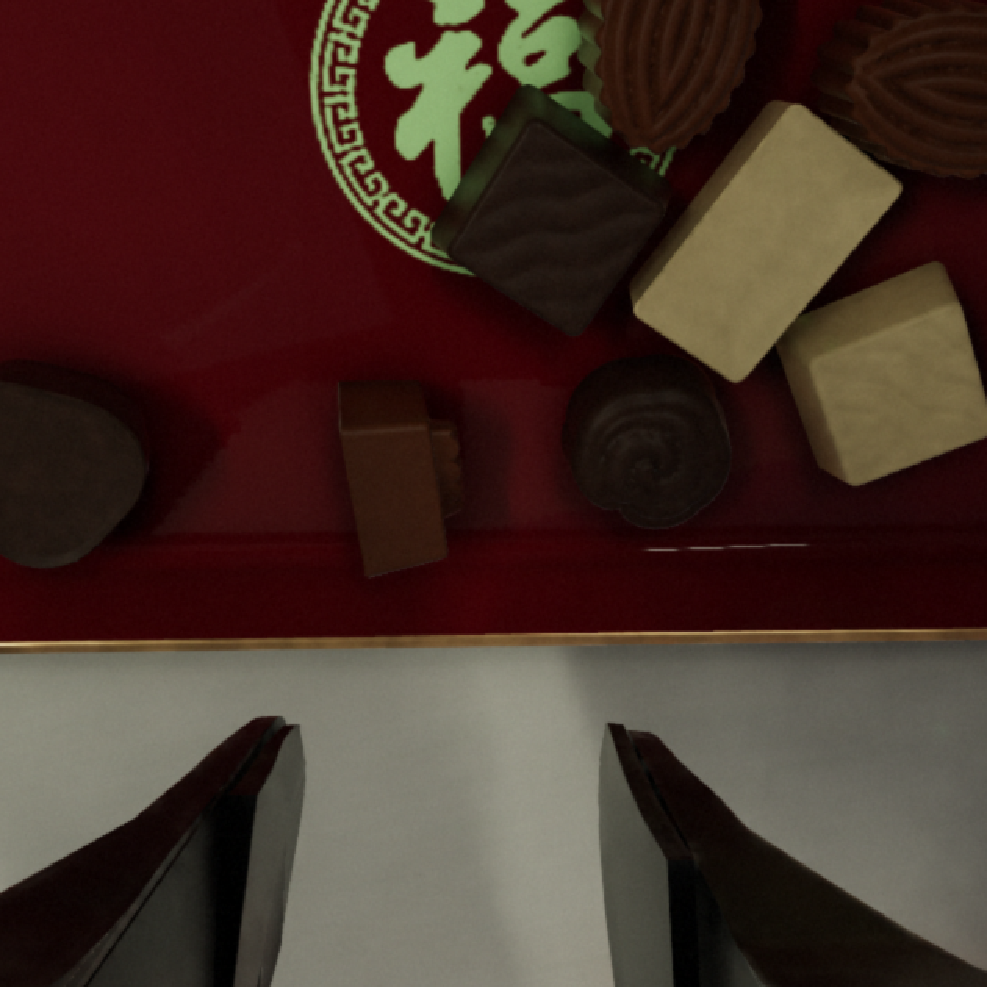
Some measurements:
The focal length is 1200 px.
Please tell me how long the white chocolate at (787, 230) is. Use a full sentence. The object referred to as the white chocolate at (787, 230) is roughly 1.4 inches long.
Please tell me how long the brown chocolate at (412, 485) is. Use a full sentence. The object referred to as the brown chocolate at (412, 485) is roughly 1.2 inches long.
Do you know how wide the dark chocolate at (537, 163) is? Use a full sentence. The dark chocolate at (537, 163) is approximately 1.1 inches in width.
For a two-finger grasp, how wide is the white chocolate at (787, 230)? Use a full sentence. The white chocolate at (787, 230) is approximately 0.9 inches in width.
The dark chocolate at (537, 163) is how far from the camera? Use a full sentence. The distance between the lens and the dark chocolate at (537, 163) is 6.7 inches.
What's the brown chocolate at (412, 485)'s width? Use a full sentence. Width-wise, the brown chocolate at (412, 485) comes in at 0.7 inches.
